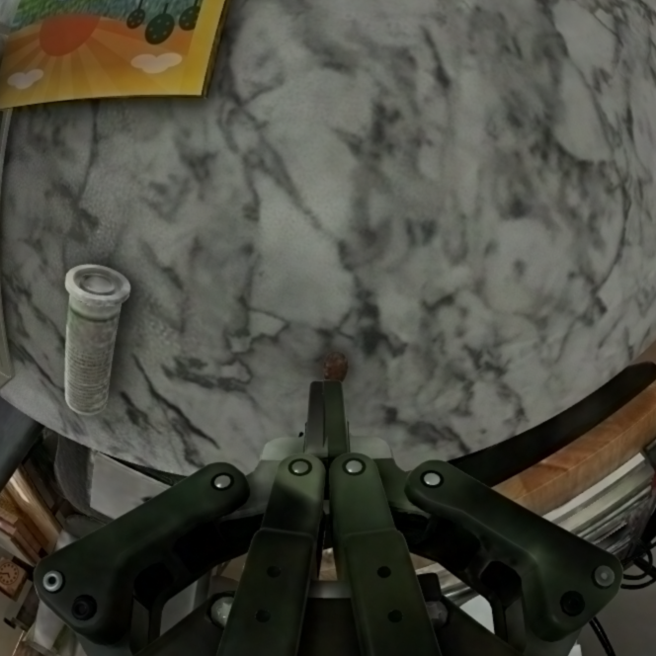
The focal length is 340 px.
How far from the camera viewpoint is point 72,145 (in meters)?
0.125

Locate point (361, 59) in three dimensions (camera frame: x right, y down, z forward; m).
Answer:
(0.015, -0.115, 0.115)

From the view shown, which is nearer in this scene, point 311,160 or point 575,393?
point 311,160

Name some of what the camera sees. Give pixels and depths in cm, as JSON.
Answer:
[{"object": "almond", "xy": [339, 361], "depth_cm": 16.5}, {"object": "white cylindrical bottle", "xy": [90, 347], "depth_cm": 14.1}]

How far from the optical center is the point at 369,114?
0.412 feet

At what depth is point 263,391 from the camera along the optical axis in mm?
184

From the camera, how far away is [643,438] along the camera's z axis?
0.842ft

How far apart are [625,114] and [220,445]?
1.053ft

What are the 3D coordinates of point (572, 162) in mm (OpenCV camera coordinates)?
(127, -83, 129)

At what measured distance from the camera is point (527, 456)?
12.52 inches

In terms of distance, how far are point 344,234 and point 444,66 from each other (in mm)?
93

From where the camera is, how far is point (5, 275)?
0.153 metres

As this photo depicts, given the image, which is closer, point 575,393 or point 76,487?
point 575,393

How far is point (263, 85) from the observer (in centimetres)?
12.0

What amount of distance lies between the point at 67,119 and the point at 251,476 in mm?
192

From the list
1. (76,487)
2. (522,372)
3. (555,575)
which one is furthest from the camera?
(76,487)

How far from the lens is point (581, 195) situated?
0.446ft

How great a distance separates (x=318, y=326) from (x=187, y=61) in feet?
0.460
